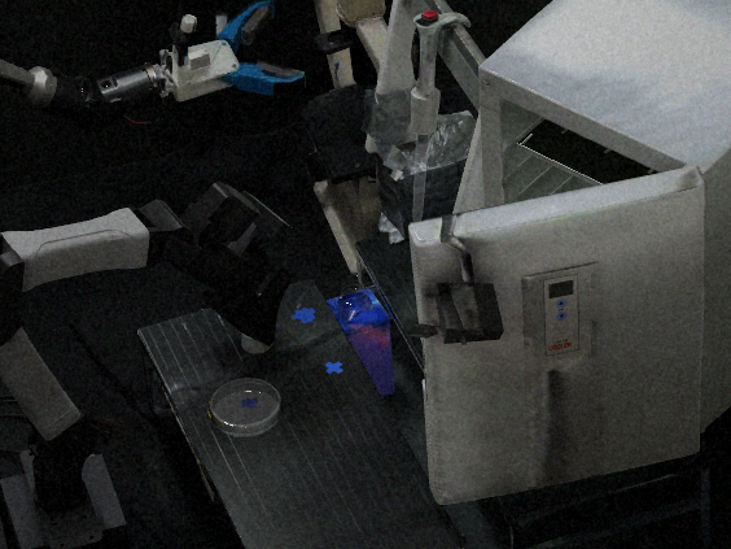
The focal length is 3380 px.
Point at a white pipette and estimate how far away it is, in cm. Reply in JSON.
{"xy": [437, 22], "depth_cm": 429.6}
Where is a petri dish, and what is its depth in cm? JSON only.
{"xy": [263, 404], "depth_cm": 432.1}
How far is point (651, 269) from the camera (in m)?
3.954
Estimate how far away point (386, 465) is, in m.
4.251
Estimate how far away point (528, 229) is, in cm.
386.8
